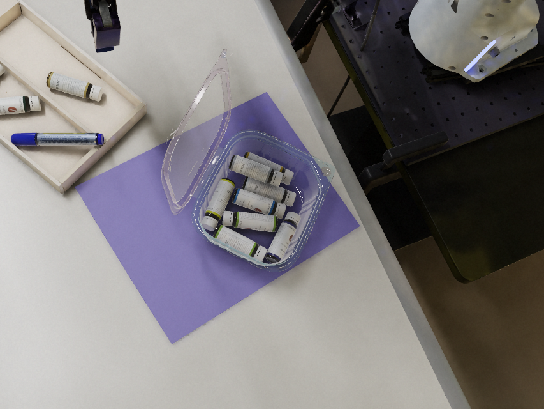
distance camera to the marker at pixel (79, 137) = 90.6cm.
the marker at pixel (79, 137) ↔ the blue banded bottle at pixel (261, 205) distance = 27.1cm.
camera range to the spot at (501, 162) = 104.6cm.
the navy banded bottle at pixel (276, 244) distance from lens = 91.8cm.
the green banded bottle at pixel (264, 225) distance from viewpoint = 92.7cm.
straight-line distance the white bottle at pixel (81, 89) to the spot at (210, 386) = 46.2cm.
